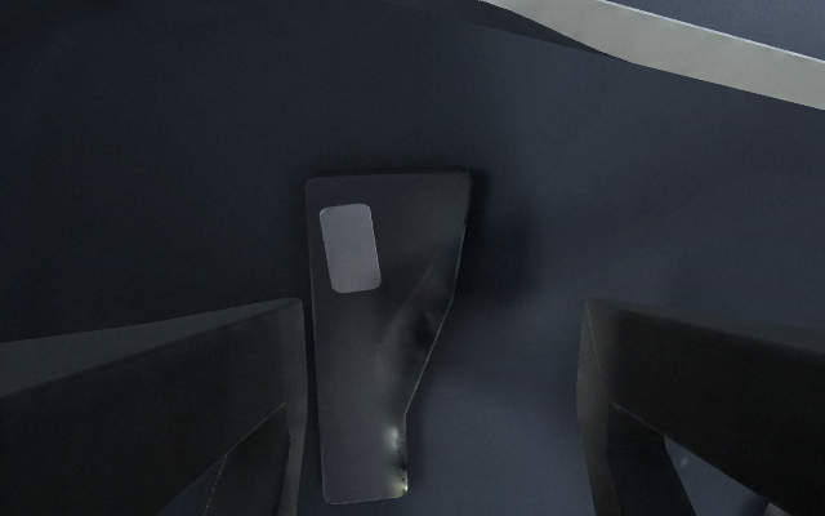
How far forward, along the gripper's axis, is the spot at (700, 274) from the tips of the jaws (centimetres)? 1.6 centimetres.
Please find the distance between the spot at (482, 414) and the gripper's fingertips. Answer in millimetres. 25 millimetres.
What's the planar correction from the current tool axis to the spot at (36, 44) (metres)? 0.047 metres to the left; 0.034 metres up.
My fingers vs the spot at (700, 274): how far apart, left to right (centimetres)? 3.5 centimetres to the right.
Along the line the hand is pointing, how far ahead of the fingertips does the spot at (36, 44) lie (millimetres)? 12 millimetres.
